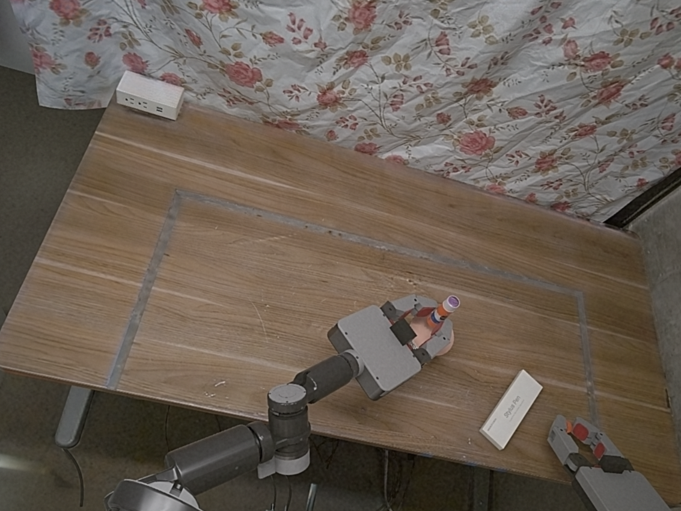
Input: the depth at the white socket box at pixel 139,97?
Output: Approximately 133 centimetres.
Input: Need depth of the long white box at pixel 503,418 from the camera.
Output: Approximately 123 centimetres.
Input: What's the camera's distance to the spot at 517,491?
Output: Approximately 192 centimetres.
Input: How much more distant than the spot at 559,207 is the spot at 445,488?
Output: Approximately 39 centimetres.
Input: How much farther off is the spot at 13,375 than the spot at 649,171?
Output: Approximately 32 centimetres.
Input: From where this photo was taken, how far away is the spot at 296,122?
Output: Approximately 143 centimetres.
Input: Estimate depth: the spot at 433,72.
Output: Approximately 126 centimetres.
